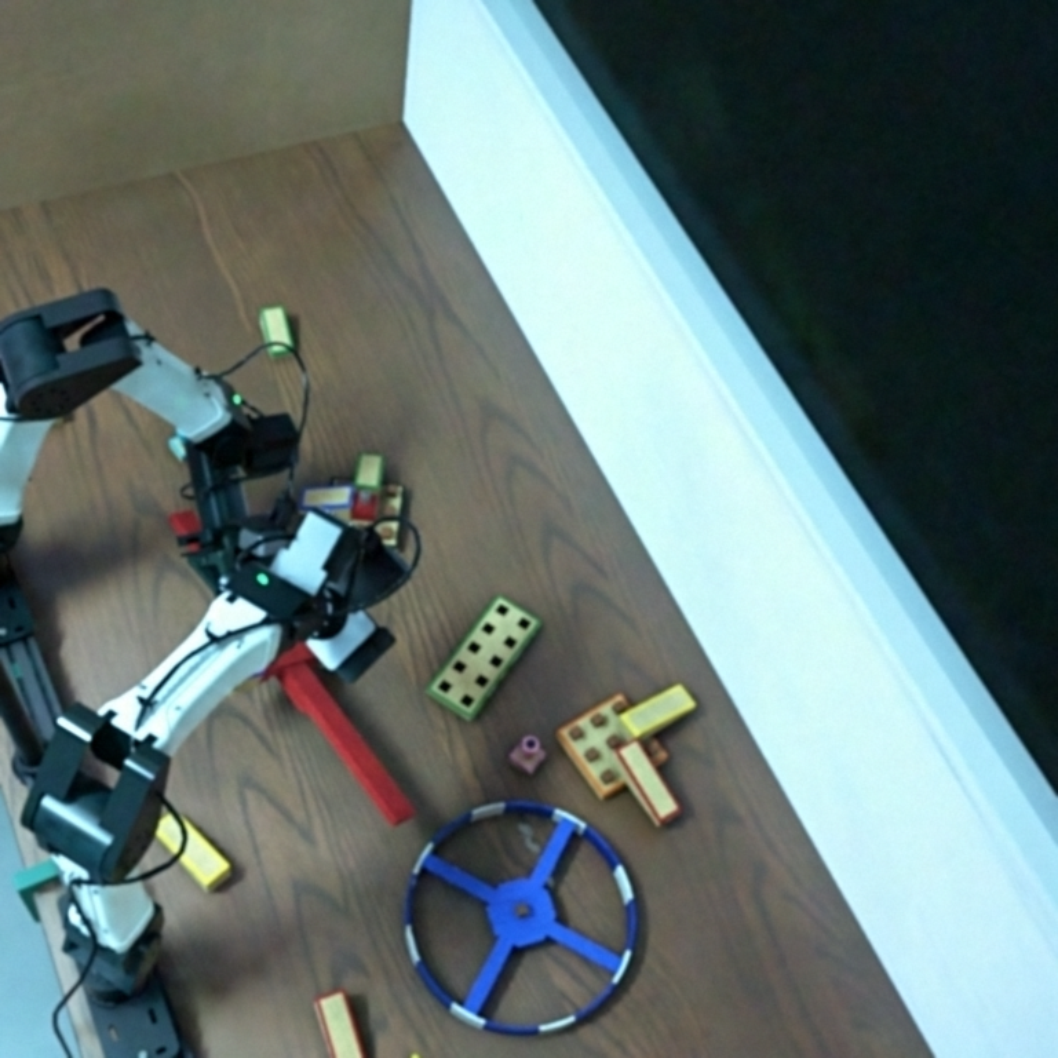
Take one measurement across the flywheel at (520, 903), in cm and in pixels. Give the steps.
Real span: about 26.0 cm
Edges: (520, 801), (520, 1035)
Apparent span = 1035 - 801 = 234 px
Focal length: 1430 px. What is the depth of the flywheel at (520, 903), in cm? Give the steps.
Depth = focal length * real span / apparent span = 1430 * 26.0 / 234 = 158.9 cm
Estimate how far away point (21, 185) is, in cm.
200.2
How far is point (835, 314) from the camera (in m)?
1.402
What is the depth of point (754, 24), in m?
1.377
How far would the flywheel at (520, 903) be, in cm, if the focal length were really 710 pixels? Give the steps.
Depth = focal length * real span / apparent span = 710 * 26.0 / 234 = 78.9 cm
